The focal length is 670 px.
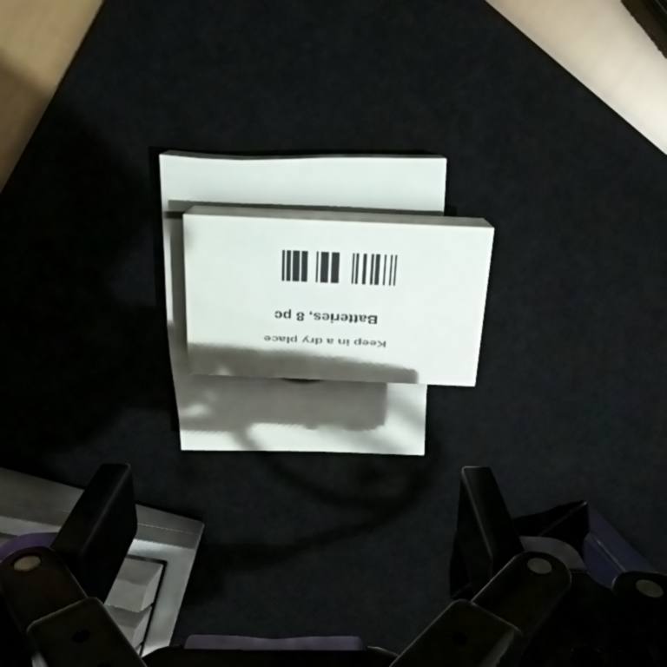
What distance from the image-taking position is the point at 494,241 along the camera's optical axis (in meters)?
0.215

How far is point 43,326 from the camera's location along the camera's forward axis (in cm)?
22.8

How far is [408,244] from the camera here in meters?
0.188

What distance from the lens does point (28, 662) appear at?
5.13 inches

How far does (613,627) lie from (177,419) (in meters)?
0.160

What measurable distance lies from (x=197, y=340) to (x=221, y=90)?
75 millimetres

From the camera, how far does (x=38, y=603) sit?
4.70 inches

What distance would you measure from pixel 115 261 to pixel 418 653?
0.162m

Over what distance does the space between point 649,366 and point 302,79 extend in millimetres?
149

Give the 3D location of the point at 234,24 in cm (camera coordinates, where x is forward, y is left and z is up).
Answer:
(19.5, 2.9, 9.0)

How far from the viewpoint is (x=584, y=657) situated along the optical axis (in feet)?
0.413

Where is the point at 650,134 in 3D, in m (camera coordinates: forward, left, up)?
(0.207, -0.098, 0.062)

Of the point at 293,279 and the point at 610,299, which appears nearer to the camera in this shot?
the point at 293,279

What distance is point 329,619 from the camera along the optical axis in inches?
10.53

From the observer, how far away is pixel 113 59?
19.9 cm

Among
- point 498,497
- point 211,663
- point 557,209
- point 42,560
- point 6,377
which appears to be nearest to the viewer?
point 211,663

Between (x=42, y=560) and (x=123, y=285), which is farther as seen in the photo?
(x=123, y=285)
